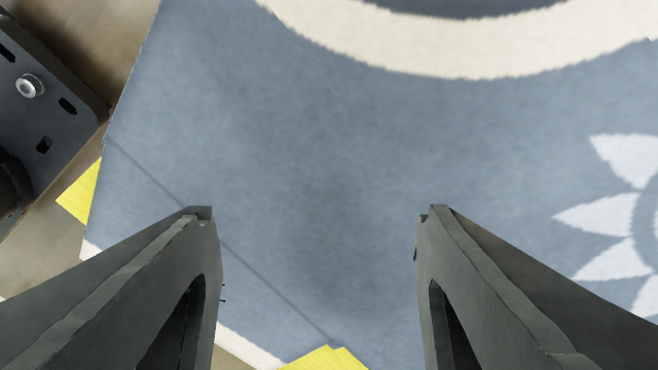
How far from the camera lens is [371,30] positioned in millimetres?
109

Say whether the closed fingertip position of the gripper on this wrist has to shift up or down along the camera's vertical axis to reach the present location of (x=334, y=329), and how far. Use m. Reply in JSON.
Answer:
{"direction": "down", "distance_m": 0.049}

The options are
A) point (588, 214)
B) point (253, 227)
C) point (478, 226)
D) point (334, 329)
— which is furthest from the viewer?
point (334, 329)

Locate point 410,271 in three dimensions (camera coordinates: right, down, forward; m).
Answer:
(0.028, 0.030, 0.152)

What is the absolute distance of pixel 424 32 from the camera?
0.106 meters

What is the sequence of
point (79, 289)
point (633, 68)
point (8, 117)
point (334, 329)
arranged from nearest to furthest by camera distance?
point (79, 289) < point (633, 68) < point (334, 329) < point (8, 117)

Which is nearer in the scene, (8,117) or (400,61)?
(400,61)

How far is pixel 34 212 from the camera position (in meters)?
0.337

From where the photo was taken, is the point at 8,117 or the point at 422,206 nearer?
the point at 422,206

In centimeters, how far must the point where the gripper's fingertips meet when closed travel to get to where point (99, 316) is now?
4.5

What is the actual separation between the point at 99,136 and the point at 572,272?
0.882 ft

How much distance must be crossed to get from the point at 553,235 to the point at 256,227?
3.72 inches

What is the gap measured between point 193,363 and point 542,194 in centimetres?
10.2

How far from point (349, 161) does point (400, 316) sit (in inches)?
2.71

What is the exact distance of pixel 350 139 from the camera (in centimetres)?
12.7

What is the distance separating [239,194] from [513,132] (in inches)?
3.36

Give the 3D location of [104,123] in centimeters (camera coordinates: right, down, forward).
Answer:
(-11.8, -3.2, 23.5)

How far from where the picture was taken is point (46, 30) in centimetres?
24.5

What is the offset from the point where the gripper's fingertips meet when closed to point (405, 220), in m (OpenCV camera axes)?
(0.026, 0.003, 0.060)

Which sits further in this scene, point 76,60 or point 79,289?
point 76,60

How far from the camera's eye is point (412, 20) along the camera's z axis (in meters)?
0.105

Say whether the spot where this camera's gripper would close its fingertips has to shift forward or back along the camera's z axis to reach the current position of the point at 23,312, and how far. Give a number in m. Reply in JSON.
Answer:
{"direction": "back", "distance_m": 0.041}

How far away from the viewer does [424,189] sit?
0.434 feet

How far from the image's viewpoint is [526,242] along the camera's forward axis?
136 millimetres

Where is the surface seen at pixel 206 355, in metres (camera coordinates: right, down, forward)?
(-0.020, 0.027, 0.071)

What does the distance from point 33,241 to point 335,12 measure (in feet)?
1.169

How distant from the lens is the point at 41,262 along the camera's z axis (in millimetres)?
373
